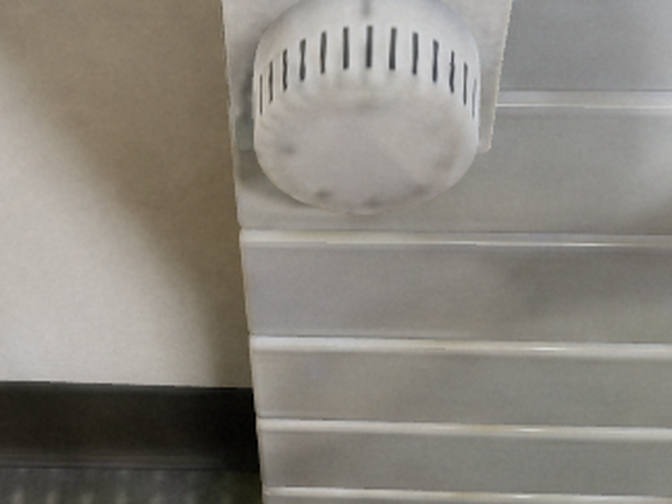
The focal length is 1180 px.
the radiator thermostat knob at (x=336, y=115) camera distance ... 0.303 meters
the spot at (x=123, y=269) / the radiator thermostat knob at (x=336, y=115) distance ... 0.392 meters
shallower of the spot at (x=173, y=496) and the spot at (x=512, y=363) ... The spot at (x=512, y=363)
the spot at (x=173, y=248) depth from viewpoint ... 0.656 meters
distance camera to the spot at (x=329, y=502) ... 0.618 meters
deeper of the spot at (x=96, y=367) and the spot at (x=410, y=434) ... The spot at (x=96, y=367)
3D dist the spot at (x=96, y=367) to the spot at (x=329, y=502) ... 0.219 meters
